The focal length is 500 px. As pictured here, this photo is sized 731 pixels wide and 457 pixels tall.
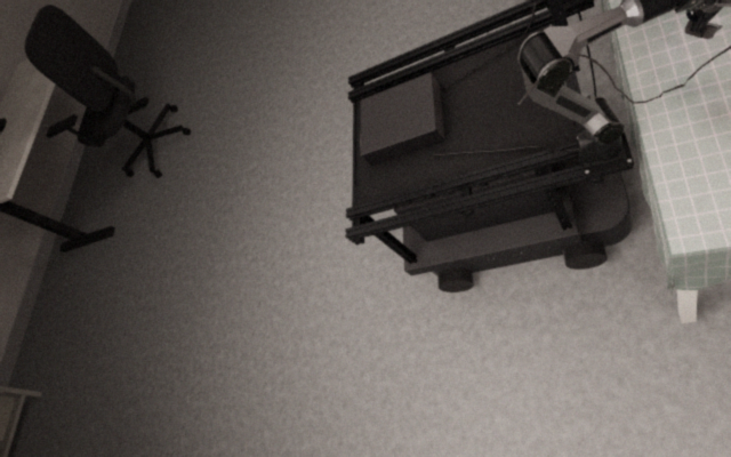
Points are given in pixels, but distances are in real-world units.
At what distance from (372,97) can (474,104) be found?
1.125 ft

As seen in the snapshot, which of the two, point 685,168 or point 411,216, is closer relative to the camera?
point 685,168

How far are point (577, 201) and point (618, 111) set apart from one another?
1.778ft

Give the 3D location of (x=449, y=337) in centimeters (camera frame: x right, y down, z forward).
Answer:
(33.6, 43.7, 200.2)

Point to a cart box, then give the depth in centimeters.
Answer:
(390, 122), 158.1 centimeters

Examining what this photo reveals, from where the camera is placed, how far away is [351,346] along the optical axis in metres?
2.215

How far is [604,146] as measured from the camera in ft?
3.804

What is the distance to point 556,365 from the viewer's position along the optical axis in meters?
1.761

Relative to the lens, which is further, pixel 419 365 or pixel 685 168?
pixel 419 365

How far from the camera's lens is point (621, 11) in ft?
2.883

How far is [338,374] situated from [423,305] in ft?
1.585

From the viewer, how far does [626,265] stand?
1777mm

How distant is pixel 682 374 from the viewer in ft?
5.142

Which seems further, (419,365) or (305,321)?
(305,321)

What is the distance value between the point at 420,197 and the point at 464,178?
138 mm

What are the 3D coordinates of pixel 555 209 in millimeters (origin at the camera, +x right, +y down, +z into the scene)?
(592, -59, 1558)

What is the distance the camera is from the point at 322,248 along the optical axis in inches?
99.68

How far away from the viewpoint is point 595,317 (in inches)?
69.29
